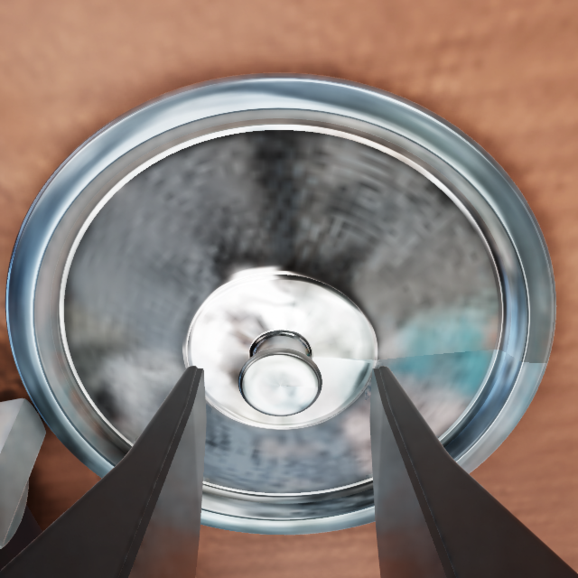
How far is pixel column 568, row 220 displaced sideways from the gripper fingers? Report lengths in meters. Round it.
Close to 0.05 meters right.
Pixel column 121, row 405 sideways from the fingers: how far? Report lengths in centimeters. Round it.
About 3 centimeters left, I think.
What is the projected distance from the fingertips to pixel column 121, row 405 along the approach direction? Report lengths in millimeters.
10 millimeters or so.
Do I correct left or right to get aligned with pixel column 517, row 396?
Right, judging by the image.
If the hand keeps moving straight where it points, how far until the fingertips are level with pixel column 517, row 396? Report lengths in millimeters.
Approx. 7 millimeters.
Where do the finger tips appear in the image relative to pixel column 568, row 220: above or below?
The finger tips appear below pixel column 568, row 220 in the image.
